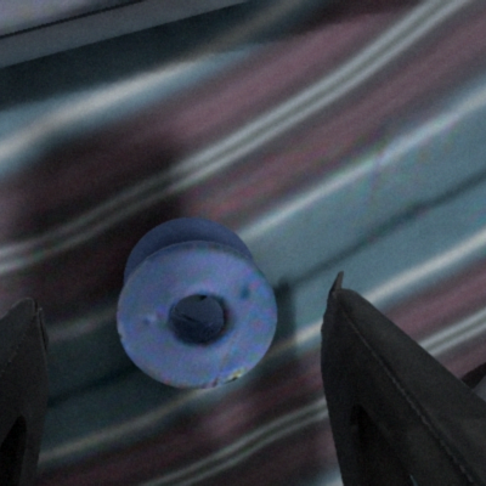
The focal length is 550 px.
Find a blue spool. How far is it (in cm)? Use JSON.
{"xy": [241, 288], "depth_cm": 10.2}
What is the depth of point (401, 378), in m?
0.07
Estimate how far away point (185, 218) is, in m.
0.12
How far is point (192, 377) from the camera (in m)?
0.11
